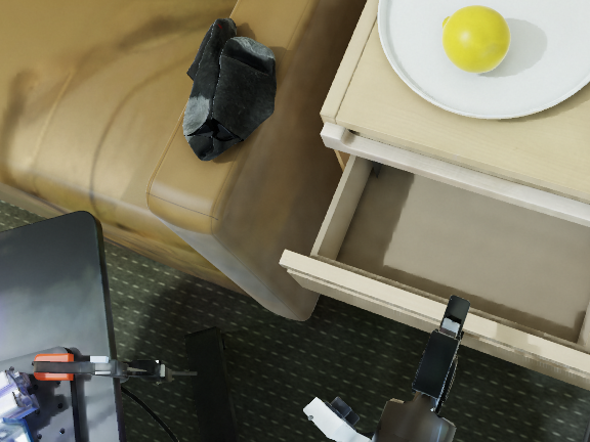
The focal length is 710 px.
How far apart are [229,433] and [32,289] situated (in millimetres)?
674

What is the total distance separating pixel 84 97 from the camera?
3.944ft

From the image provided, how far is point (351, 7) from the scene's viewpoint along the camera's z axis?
1034 millimetres

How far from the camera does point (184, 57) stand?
1186 mm

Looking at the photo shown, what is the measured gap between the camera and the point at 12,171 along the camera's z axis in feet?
3.965

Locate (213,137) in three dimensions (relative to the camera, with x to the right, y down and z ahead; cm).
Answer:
(-9.2, -9.5, 81.2)

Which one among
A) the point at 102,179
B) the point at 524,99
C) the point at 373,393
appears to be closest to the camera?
the point at 524,99

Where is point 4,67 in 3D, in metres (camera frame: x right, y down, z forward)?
(-0.505, -0.269, 1.263)

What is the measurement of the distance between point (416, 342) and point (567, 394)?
0.304 meters

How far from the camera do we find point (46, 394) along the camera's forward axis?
0.753 m

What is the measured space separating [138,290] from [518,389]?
82.9 cm

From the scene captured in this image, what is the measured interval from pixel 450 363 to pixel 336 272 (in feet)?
0.644

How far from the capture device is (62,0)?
4.222 feet

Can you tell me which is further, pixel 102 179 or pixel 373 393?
pixel 373 393

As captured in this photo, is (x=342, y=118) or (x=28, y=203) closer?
(x=342, y=118)

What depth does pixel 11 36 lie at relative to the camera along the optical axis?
1284 millimetres

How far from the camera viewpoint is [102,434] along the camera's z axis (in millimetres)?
740
